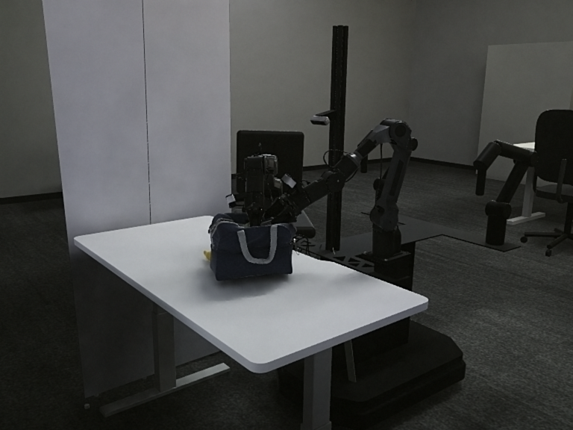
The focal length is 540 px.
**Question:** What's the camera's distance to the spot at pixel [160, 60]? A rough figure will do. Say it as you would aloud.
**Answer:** two hundred fourteen centimetres

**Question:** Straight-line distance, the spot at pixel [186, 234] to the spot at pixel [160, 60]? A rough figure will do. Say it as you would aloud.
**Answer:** seventy centimetres

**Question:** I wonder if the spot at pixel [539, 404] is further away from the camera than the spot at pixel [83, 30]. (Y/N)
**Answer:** Y

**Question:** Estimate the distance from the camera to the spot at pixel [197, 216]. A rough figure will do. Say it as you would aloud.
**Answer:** two hundred thirty-nine centimetres

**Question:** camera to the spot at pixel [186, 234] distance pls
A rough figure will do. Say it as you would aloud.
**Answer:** two hundred nine centimetres

